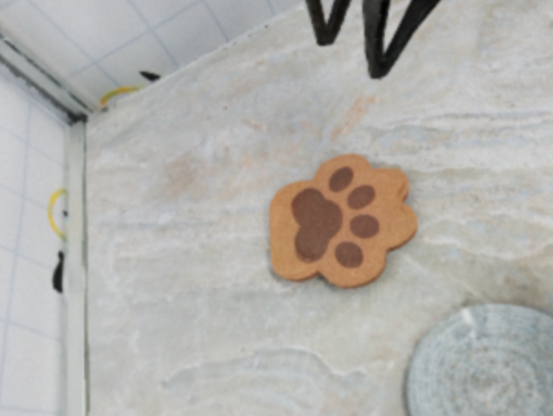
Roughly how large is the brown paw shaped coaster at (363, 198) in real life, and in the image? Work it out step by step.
Real span ~ 12.4 cm
Edges: (269, 221), (417, 221)
Apparent span = 417 - 269 = 148 px
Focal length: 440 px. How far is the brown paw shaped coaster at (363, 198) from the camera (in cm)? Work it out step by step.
Depth = focal length * real span / apparent span = 440 * 12.4 / 148 = 36.9 cm
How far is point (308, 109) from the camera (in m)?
0.42
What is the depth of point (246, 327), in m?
0.34
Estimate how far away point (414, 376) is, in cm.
27.8
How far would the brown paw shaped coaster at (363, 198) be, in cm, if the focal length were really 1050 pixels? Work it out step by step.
Depth = focal length * real span / apparent span = 1050 * 12.4 / 148 = 88.0 cm
